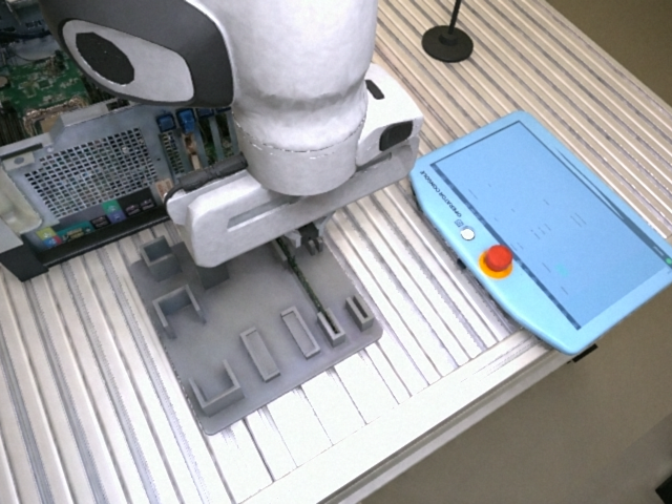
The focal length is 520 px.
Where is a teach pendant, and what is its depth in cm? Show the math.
Pixel: (481, 197)
Edges: (449, 142), (626, 316)
Size in pixels = √((626 − 449)² + (316 − 142)²) = 248 px
True size ≈ 29.6 cm
Depth = focal length × true size ÷ size in pixels = 520 × 29.6 ÷ 248 = 62.1 cm
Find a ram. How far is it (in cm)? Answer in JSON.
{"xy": [282, 248], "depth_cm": 58.6}
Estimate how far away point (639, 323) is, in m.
1.370
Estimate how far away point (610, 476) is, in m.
1.168
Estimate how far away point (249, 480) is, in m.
0.498
